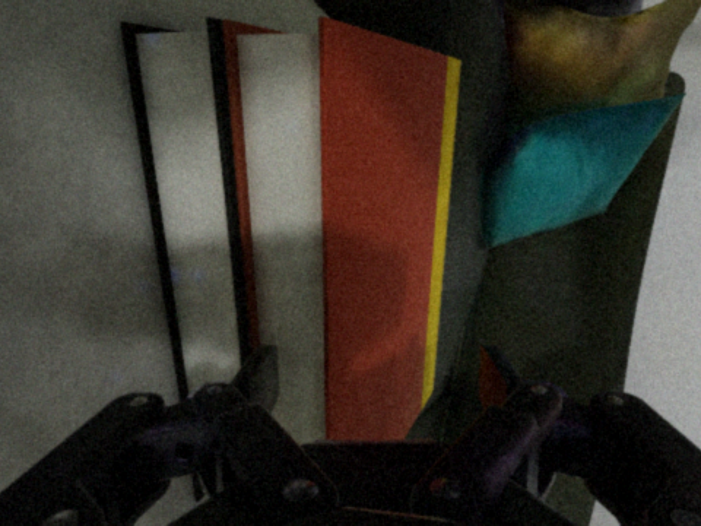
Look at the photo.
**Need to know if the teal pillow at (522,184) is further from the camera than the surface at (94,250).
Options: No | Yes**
Yes

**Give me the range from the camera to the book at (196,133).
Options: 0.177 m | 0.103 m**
0.177 m

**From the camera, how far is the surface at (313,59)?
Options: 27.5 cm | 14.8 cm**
14.8 cm

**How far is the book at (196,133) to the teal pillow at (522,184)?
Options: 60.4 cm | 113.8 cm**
60.4 cm

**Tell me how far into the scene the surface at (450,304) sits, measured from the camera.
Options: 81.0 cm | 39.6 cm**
81.0 cm

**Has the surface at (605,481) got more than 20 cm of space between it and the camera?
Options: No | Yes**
No

